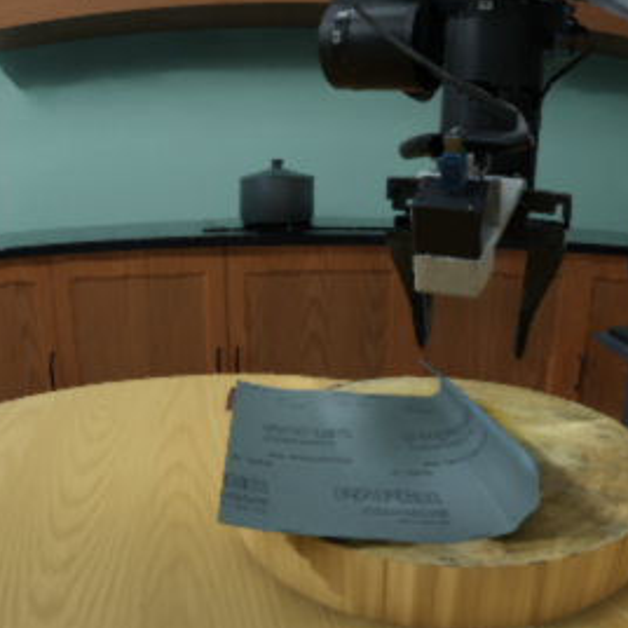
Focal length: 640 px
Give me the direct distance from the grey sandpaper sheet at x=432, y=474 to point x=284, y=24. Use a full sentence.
The actual distance between the grey sandpaper sheet at x=432, y=474 and point x=284, y=24 is close to 1.96 metres.
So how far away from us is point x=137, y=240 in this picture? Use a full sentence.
Point x=137, y=240 lies at roughly 1.60 metres from the camera.
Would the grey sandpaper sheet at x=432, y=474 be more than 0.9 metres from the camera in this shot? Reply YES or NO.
NO
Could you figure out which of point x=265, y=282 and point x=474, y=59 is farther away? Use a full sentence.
Given point x=265, y=282 and point x=474, y=59, the farther one from the lens is point x=265, y=282.
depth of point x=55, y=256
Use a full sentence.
The distance between the lens and point x=55, y=256 is 1.63 metres.
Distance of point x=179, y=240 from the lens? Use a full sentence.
The distance from the camera to point x=179, y=240 is 1.61 metres.
